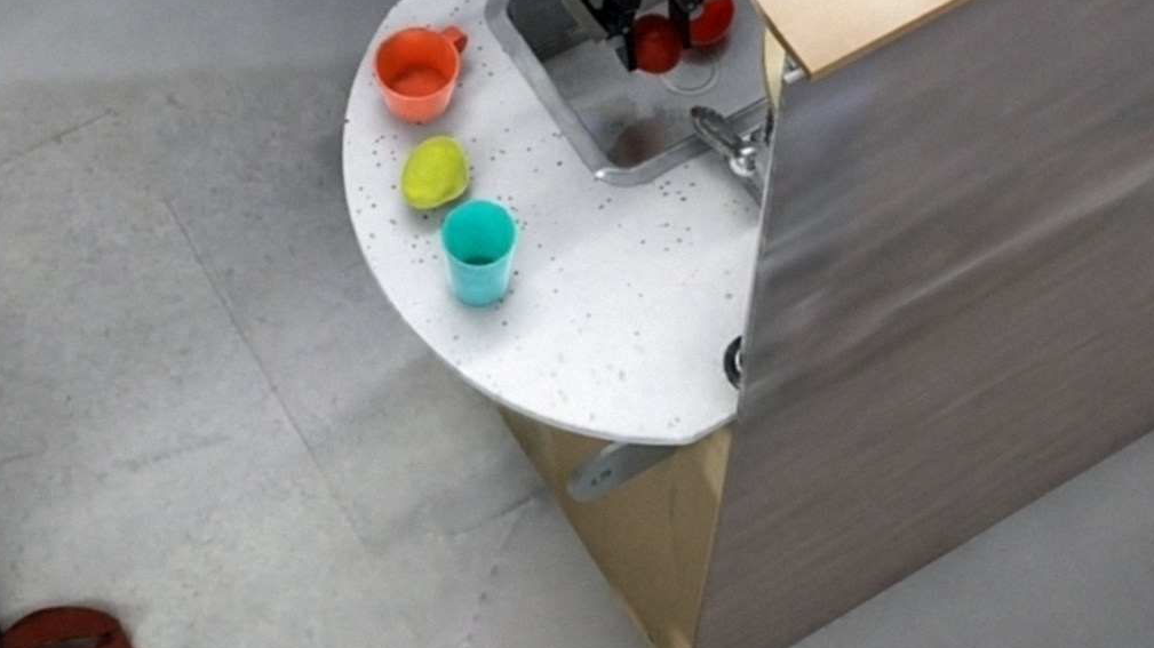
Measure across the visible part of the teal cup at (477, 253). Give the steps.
True size ~ 4.5 cm
Opposite edges: (442, 246), (511, 260)
Size in pixels = sqrt((511 - 442)**2 + (260 - 246)**2) = 70 px
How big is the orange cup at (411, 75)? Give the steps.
True size ~ 6.3 cm
Opposite edges: (399, 117), (427, 28)
Size in pixels = sqrt((427 - 399)**2 + (117 - 28)**2) = 93 px
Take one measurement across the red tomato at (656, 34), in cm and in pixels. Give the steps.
True size ~ 4.2 cm
Opposite edges: (653, 13), (662, 73)
Size in pixels = sqrt((662 - 653)**2 + (73 - 13)**2) = 61 px
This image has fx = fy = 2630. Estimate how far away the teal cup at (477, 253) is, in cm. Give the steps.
Distance = focal length * true size / size in pixels = 2630 * 4.5 / 70 = 169.1 cm
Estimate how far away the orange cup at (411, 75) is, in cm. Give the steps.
Distance = focal length * true size / size in pixels = 2630 * 6.3 / 93 = 178.2 cm
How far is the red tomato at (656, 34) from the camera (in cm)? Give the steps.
Distance = focal length * true size / size in pixels = 2630 * 4.2 / 61 = 181.1 cm
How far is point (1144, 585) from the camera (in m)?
2.22
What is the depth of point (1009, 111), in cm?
152.4
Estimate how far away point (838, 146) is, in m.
1.43
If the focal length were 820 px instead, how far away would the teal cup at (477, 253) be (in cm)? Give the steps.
Distance = focal length * true size / size in pixels = 820 * 4.5 / 70 = 52.7 cm
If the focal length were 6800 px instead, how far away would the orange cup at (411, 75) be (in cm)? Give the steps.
Distance = focal length * true size / size in pixels = 6800 * 6.3 / 93 = 460.6 cm
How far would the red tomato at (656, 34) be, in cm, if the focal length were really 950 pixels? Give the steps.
Distance = focal length * true size / size in pixels = 950 * 4.2 / 61 = 65.4 cm
